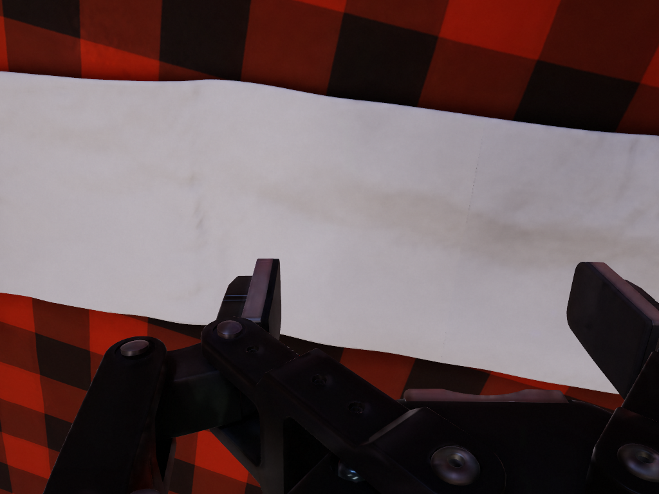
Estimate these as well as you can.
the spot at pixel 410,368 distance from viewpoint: 30.7 cm.
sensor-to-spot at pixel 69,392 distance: 38.7 cm.
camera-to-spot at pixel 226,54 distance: 24.4 cm.
